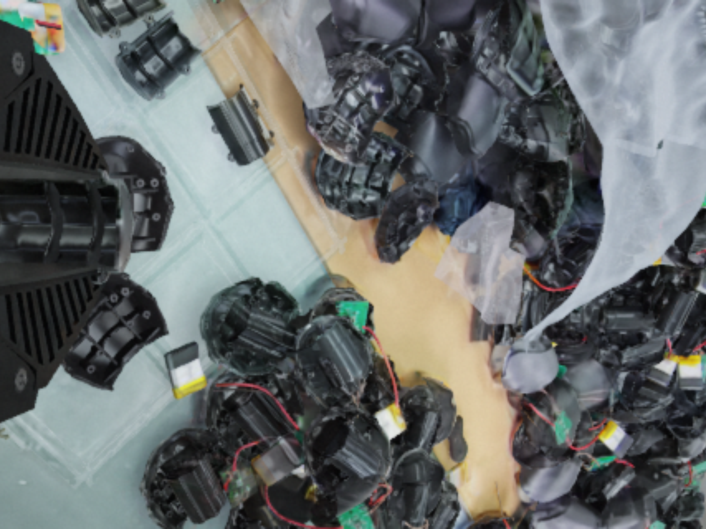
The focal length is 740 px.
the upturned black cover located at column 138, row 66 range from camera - 14.0 inches
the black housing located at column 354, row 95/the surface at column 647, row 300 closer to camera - The black housing located at column 354, row 95
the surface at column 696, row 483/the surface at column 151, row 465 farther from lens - The surface at column 696, row 483
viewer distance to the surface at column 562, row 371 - 25.0 inches
